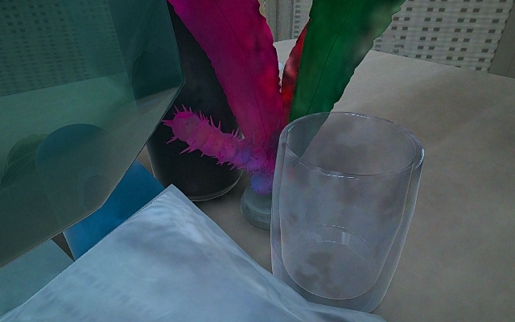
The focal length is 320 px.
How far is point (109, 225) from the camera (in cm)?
11.4
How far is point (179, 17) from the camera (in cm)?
12.7
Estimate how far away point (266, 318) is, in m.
0.07
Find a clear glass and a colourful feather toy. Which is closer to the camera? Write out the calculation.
Clear glass: pixel (320, 253), depth ~ 10.6 cm
Colourful feather toy: pixel (240, 55), depth ~ 14.5 cm
Comparison: 10.6 < 14.5
Closer to the camera: clear glass
